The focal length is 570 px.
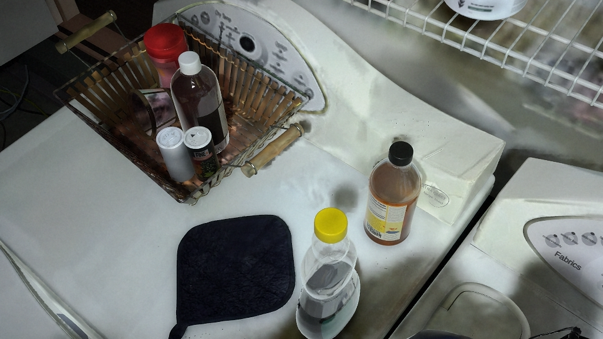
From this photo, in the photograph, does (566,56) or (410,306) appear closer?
(410,306)

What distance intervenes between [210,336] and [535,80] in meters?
0.517

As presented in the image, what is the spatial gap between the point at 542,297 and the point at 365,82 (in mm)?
409

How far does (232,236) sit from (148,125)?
0.269m

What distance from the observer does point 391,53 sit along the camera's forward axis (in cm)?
120.0

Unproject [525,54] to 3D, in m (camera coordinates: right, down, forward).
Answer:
(0.393, -0.202, 1.002)

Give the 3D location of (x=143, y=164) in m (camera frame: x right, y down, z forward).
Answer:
(-0.244, -0.008, 0.880)

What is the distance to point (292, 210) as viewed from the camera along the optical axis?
2.876ft

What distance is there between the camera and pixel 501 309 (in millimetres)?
759

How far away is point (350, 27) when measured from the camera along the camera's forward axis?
122.1cm

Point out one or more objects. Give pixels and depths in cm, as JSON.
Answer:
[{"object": "dark pot holder", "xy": [252, 259], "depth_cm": 81.3}, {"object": "small white container", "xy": [168, 138], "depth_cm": 84.5}, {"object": "black pepper shaker", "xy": [203, 147], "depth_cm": 83.2}, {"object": "wicker basket", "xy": [159, 172], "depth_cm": 92.0}, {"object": "amber bottle", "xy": [389, 204], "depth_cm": 73.9}]

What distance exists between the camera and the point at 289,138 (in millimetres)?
780

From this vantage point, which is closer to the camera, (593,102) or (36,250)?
(593,102)

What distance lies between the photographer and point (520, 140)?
114.7 centimetres

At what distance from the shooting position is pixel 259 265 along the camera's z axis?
808mm

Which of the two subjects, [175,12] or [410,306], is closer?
[410,306]

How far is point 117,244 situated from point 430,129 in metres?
0.504

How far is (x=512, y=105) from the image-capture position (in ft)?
3.601
